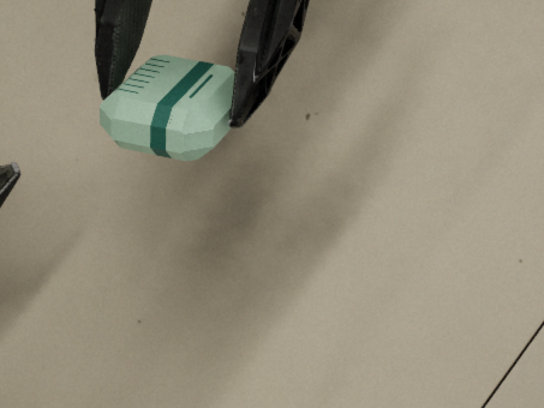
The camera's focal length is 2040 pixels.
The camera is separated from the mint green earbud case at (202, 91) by 30.1 inches.
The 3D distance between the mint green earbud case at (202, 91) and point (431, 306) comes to 7.0 inches.
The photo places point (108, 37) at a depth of 30.4 inches.
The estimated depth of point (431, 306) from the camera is 34.9 inches.
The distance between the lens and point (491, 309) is 34.9 inches.
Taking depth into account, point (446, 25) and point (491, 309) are 5.2 inches apart.
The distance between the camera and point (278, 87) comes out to 36.0 inches.
